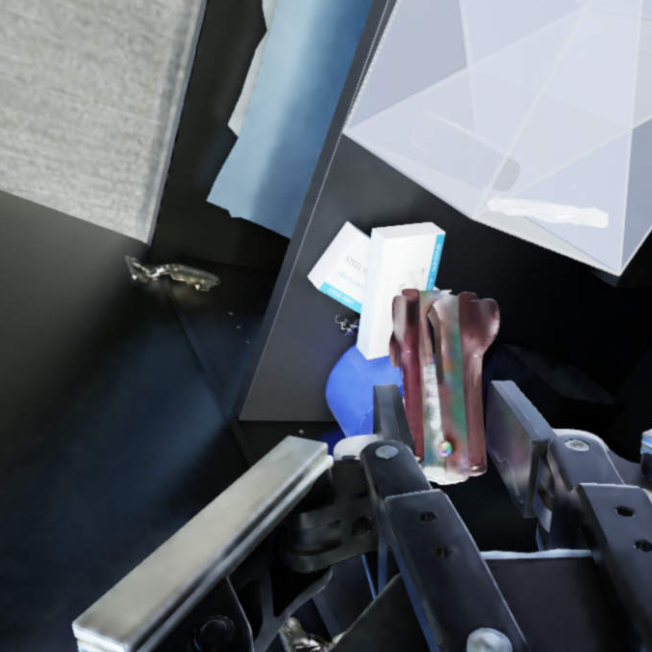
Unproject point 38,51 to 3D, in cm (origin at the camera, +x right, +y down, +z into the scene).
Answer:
(-34.3, -32.4, 75.0)

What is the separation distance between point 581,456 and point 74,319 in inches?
20.13

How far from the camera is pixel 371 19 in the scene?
0.412 m

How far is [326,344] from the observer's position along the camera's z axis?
1.738 feet

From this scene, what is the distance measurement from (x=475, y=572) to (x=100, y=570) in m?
0.299

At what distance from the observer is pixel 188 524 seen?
0.094m

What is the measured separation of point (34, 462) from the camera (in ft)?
1.203

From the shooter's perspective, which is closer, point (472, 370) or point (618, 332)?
point (472, 370)

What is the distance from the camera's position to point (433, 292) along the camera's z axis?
0.179 meters

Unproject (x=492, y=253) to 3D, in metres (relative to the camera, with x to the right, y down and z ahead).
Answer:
(0.157, -0.067, 0.558)

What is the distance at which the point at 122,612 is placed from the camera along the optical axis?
2.98 inches

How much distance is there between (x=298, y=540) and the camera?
4.64 inches

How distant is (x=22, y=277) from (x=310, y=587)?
0.533m

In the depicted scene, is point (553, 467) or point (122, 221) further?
point (122, 221)

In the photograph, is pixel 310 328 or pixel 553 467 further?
pixel 310 328

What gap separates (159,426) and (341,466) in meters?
0.367

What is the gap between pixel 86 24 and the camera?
757 mm
